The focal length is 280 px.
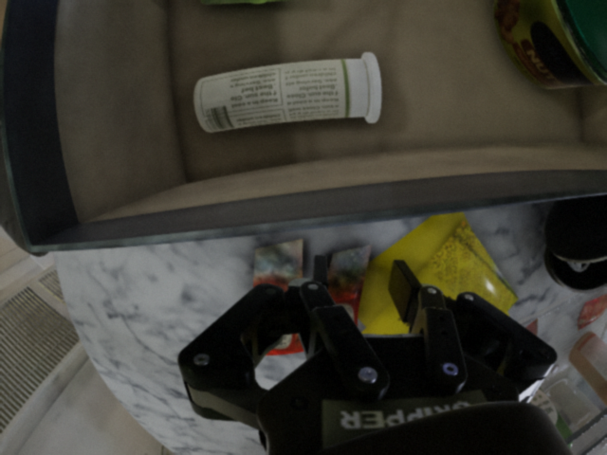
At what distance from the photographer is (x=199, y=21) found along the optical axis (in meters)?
0.128

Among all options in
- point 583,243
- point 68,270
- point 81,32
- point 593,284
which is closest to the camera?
point 81,32

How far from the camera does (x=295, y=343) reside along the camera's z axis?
0.191m

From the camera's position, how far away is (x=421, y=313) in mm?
103

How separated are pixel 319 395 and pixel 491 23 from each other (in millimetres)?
225

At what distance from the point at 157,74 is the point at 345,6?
4.50 inches

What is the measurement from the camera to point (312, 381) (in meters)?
0.071

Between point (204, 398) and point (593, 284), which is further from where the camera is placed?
point (593, 284)

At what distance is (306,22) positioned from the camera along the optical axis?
129 millimetres

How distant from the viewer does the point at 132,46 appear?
9.8 centimetres

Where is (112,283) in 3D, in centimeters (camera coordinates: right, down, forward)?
(-15.7, 4.6, 18.9)

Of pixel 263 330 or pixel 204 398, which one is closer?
pixel 204 398

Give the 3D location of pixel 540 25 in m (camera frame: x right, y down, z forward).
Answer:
(0.129, -0.111, 0.083)

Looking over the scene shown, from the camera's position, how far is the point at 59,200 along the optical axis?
63 mm

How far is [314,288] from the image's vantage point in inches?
4.66

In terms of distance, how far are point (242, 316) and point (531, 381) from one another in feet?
0.370

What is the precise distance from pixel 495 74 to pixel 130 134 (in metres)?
0.213
